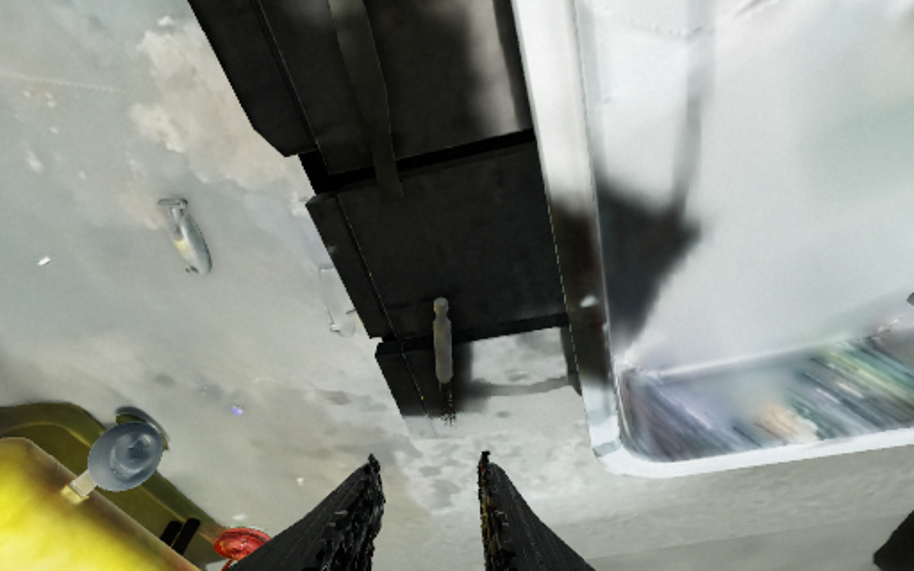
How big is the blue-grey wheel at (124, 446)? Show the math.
Physical size ≈ 11.1 cm
Edges: (124, 423), (124, 490)
Apparent size = 490 − 423 = 67 px
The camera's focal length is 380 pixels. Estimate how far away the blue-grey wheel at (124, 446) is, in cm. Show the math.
Distance from the camera = focal length × physical size ÷ apparent size = 380 × 11.1 ÷ 67 = 63.0 cm
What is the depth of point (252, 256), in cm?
51.6
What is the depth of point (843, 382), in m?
0.171
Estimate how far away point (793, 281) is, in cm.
16.4
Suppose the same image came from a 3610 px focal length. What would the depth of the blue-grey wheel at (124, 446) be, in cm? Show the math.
Distance from the camera = focal length × physical size ÷ apparent size = 3610 × 11.1 ÷ 67 = 598.1 cm
